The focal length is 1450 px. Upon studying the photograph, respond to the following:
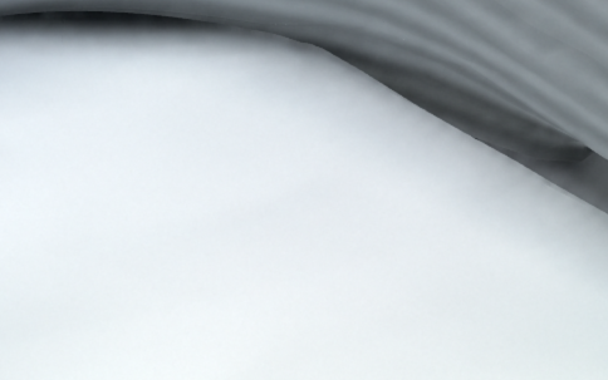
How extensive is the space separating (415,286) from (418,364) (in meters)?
0.03

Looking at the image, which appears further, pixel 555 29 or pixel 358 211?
pixel 358 211

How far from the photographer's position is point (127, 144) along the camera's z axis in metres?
0.44

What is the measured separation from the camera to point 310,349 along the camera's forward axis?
0.44 meters

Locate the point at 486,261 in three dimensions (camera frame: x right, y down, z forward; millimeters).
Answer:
(61, 24, 485)

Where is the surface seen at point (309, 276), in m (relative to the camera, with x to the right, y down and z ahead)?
(0.002, 0.027, 0.451)

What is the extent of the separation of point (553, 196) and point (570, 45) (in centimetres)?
8.1

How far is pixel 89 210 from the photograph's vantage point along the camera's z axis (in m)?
0.42

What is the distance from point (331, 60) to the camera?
489 mm

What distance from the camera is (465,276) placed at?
0.48m

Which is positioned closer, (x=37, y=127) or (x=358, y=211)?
(x=37, y=127)

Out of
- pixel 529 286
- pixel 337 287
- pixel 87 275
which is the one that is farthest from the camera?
pixel 529 286

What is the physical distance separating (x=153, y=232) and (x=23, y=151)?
1.78 inches

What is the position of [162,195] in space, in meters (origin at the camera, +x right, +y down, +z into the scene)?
(-0.043, 0.002, 0.437)

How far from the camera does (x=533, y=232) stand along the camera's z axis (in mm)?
498

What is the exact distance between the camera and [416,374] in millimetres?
456

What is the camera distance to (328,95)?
0.48m

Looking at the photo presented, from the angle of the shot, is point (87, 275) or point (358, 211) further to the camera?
point (358, 211)

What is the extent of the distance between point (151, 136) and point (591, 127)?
0.15 meters

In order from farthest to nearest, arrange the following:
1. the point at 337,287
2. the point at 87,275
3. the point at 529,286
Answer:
1. the point at 529,286
2. the point at 337,287
3. the point at 87,275

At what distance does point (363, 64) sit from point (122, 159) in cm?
10.7

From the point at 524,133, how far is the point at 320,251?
0.367ft

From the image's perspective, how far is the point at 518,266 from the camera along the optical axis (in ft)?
1.61
